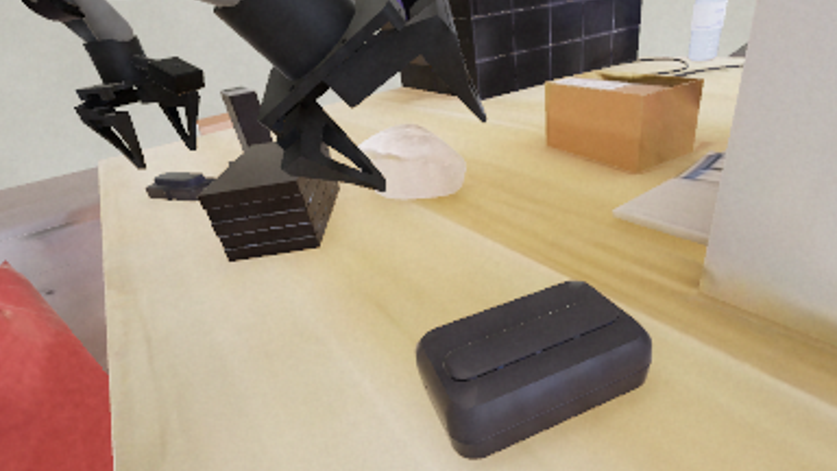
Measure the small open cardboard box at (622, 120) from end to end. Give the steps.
Real span ≈ 18.3 cm
Edge pixels: (545, 114), (697, 127)
Span in pixels = √((697 - 545)² + (127 - 114)²) = 153 px
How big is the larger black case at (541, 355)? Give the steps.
Real span ≈ 11.3 cm
Edge pixels: (432, 405), (629, 315)
Span in pixels = √((629 - 432)² + (405 - 315)²) = 217 px
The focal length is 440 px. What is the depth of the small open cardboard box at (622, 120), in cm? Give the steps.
Distance from the camera = focal length · real span / span in pixels = 440 · 18.3 / 153 = 52.6 cm
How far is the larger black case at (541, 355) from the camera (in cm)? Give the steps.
Distance from the camera = focal length · real span / span in pixels = 440 · 11.3 / 217 = 22.9 cm
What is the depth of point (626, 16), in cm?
103.2
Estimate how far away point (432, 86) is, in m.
1.056
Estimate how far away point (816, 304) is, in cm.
24.5
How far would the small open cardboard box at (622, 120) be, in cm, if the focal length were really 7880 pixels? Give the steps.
Distance from the camera = focal length · real span / span in pixels = 7880 · 18.3 / 153 = 942.5 cm
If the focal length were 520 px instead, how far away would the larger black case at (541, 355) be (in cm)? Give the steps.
Distance from the camera = focal length · real span / span in pixels = 520 · 11.3 / 217 = 27.1 cm
